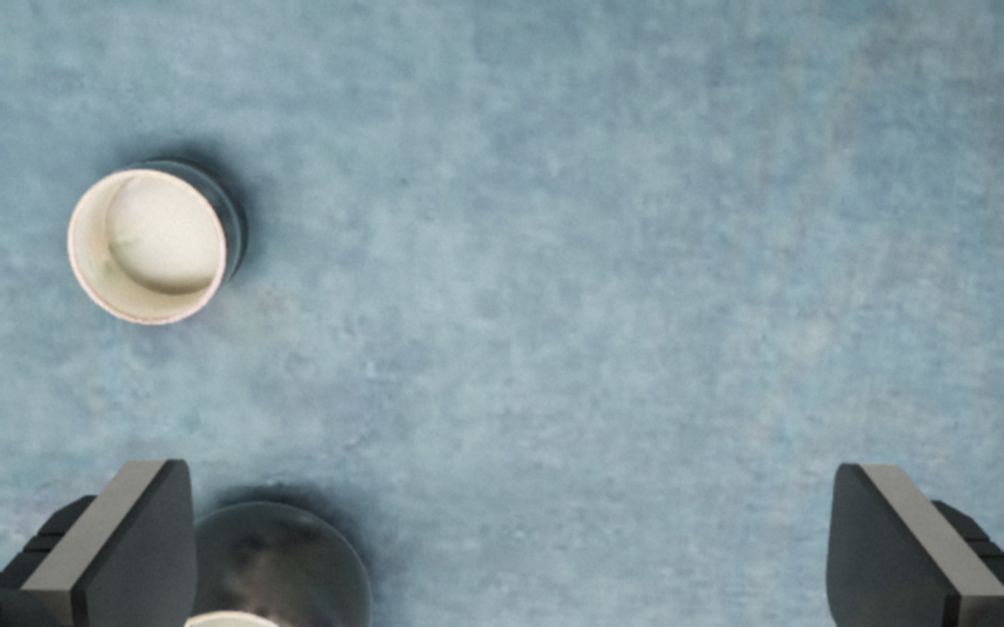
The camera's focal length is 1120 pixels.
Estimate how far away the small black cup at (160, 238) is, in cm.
40.4
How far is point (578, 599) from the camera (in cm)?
47.5
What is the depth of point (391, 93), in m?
0.42
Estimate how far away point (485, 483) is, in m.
0.46
